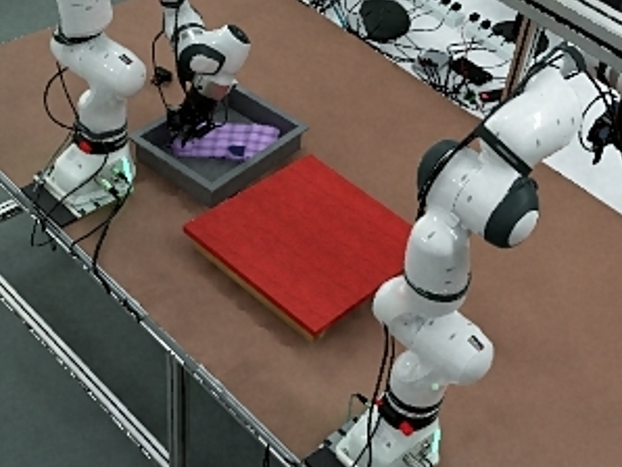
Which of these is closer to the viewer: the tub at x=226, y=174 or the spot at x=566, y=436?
The spot at x=566, y=436
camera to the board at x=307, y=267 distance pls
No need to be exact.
About 2.3 meters
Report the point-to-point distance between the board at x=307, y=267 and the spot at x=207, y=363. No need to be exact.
About 0.3 meters
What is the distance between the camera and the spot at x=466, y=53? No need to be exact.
About 3.1 meters
